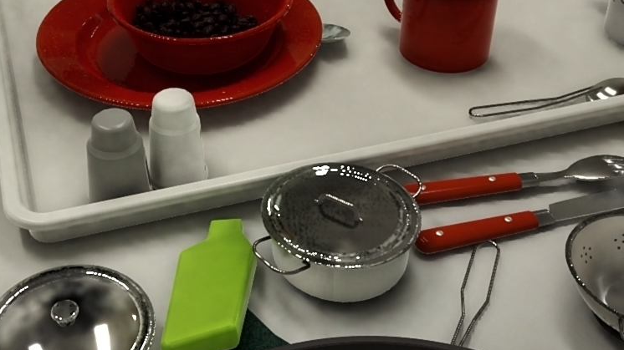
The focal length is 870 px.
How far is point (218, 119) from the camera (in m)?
0.705
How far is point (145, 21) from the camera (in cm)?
79.6
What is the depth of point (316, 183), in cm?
58.0
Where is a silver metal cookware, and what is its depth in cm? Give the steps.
Pixel: (343, 206)
Endpoints: (261, 210), (418, 220)
Span in the image = √((418 - 261)² + (220 - 210)²) = 157 px
Real span ≈ 9.8 cm
Distance = focal length · real span / span in the image = 870 · 9.8 / 157 = 54.3 cm
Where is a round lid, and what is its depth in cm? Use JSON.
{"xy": [33, 330], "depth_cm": 49.2}
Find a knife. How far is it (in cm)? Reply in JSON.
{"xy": [517, 221], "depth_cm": 58.4}
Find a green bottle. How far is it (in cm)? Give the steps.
Pixel: (199, 331)
Endpoints: (173, 285), (248, 301)
Span in the image = √((248 - 173)² + (301 - 285)²) = 77 px
Real span ≈ 4.6 cm
Distance = focal length · real span / span in the image = 870 · 4.6 / 77 = 52.0 cm
